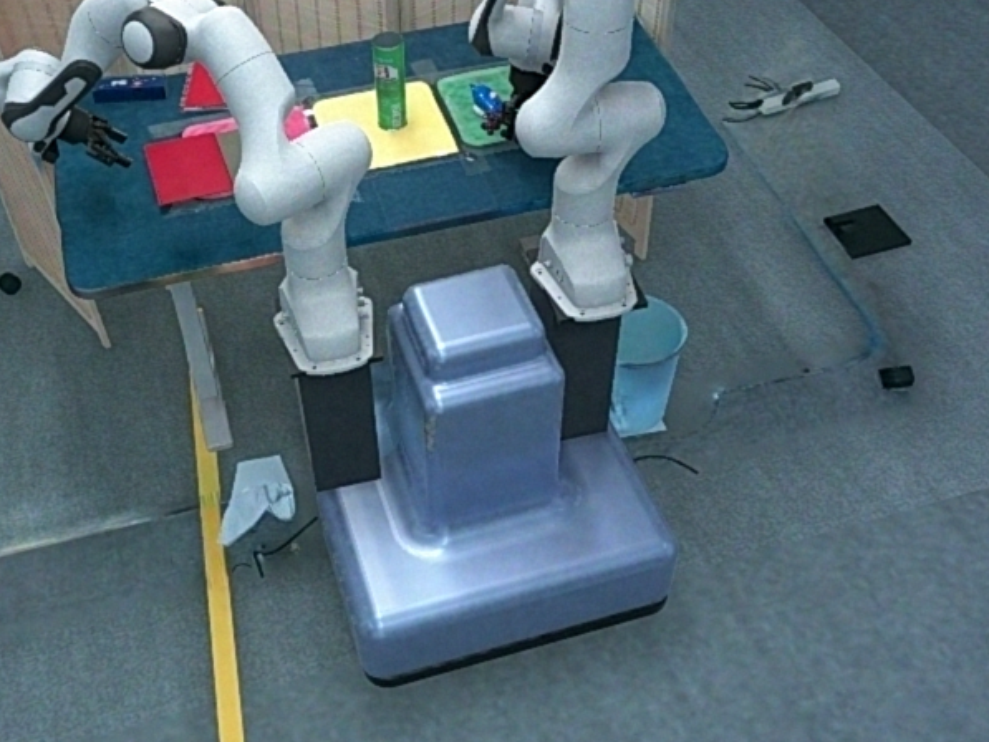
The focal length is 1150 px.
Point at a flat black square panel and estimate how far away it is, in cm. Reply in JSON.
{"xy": [875, 237], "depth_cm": 326.8}
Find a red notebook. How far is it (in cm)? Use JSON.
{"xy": [194, 171], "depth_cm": 247.5}
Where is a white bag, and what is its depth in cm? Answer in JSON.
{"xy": [242, 507], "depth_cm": 277.7}
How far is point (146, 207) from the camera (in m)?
2.43
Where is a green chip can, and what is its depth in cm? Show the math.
Location: (388, 100)
Edge pixels: (386, 31), (394, 130)
Size in pixels = sqrt((394 - 386)^2 + (130 - 31)^2) = 99 px
True size ≈ 21.5 cm
Distance = focal length * true size / size in pixels = 1150 * 21.5 / 99 = 249.7 cm
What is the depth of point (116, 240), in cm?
236.0
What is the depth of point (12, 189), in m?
3.14
